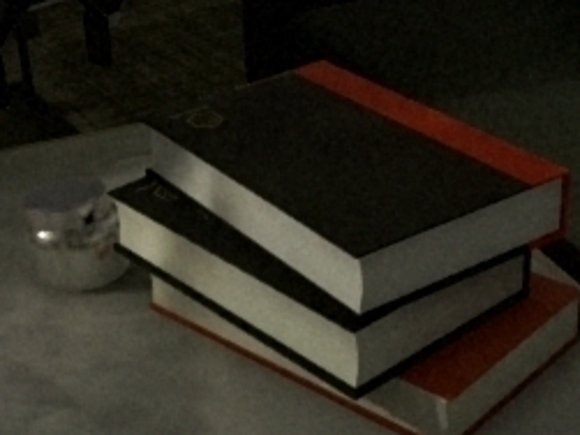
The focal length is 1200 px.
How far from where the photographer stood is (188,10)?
2.786 metres

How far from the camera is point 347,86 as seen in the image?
2.767ft

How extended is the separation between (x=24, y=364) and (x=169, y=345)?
0.097 meters

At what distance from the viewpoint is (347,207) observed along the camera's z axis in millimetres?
688

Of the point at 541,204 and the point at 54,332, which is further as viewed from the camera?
the point at 54,332

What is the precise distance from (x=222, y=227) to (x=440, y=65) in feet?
1.927

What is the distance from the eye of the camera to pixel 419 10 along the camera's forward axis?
144.6 cm

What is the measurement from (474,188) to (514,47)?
2.126 ft

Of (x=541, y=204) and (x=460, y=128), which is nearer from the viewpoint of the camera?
(x=541, y=204)

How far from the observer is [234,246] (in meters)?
0.744

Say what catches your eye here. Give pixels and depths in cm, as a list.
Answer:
- short silver cylinder [77,257]: 85.0 cm
- red-spined black book [370,200]: 69.4 cm
- silver disc [51,207]: 85.0 cm

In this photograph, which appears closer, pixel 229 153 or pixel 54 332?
pixel 229 153

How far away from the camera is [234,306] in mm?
751

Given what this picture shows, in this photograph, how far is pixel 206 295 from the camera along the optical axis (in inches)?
30.35

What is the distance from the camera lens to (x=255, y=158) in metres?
0.749

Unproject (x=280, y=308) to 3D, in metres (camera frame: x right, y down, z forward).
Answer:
(-0.006, 0.054, 0.715)

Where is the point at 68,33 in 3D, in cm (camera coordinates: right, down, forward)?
(-50.4, -41.8, 269.0)

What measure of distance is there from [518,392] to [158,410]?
219 mm
